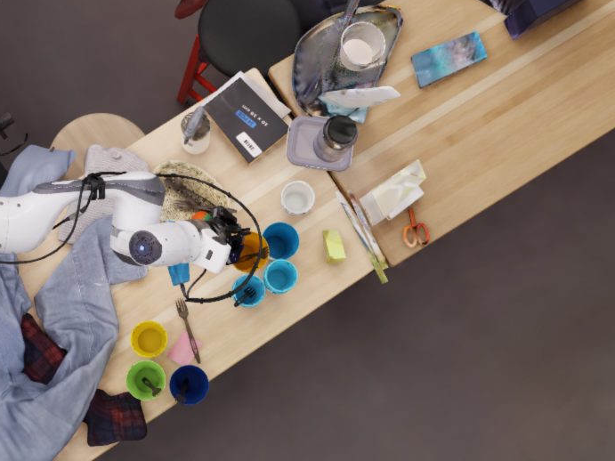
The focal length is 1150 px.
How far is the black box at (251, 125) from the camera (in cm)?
289.1
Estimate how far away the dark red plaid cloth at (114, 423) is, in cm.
268.3
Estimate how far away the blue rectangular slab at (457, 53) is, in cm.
304.6
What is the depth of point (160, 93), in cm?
389.0
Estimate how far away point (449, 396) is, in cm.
382.7
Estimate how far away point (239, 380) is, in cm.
377.9
